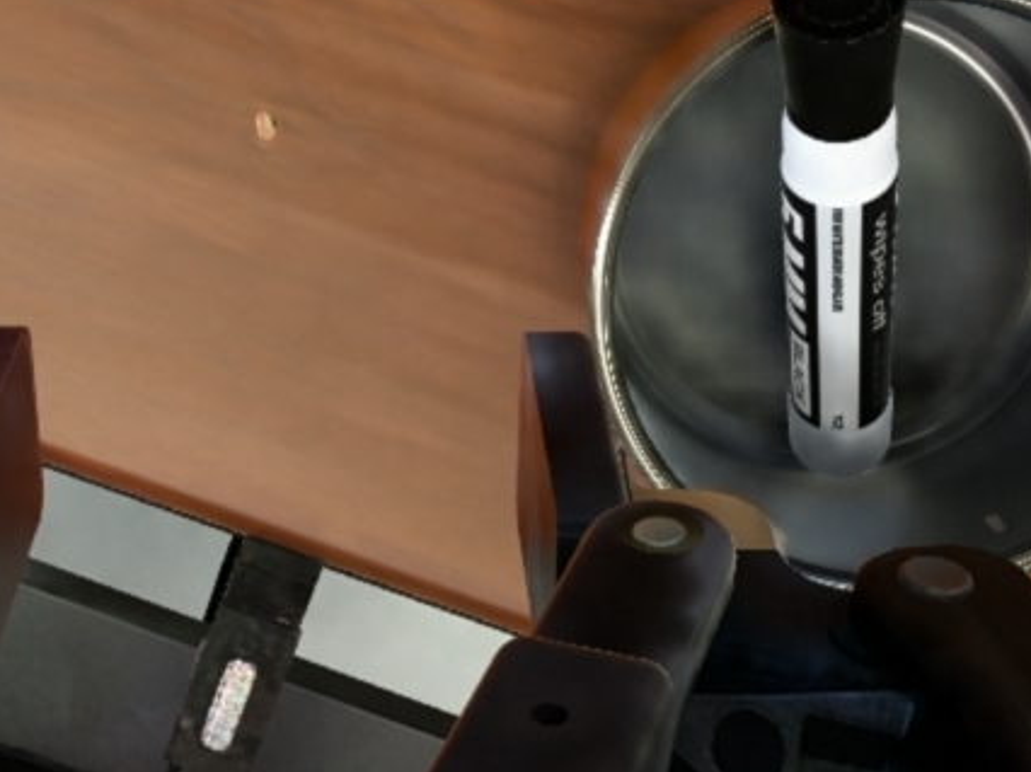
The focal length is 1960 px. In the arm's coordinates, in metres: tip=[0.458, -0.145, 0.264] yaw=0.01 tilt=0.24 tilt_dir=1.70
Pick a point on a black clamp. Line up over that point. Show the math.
Black clamp: pixel (219, 690)
Where the gripper would land: (352, 188)
Gap right in the picture ≈ -0.023 m
Gap up in the picture ≈ -0.090 m
Picture right, in the arm's axes = (cos(yaw), sin(yaw)) = (cos(0.01), sin(0.01)) = (1.000, 0.010)
Picture up, in the arm's axes = (-sin(yaw), cos(yaw)) = (-0.010, 1.000)
Move = gap right · picture right + gap up · picture up = -0.023 · (1.000, 0.010) + (-0.090) · (-0.010, 1.000) = (-0.022, -0.090) m
New position = tip + move = (0.458, -0.145) + (-0.022, -0.090) = (0.436, -0.235) m
Length of the move = √((-0.022)² + (-0.090)²) = 0.093 m
Lined up before the move (within 0.02 m)? 0.093 ≥ 0.02, so no
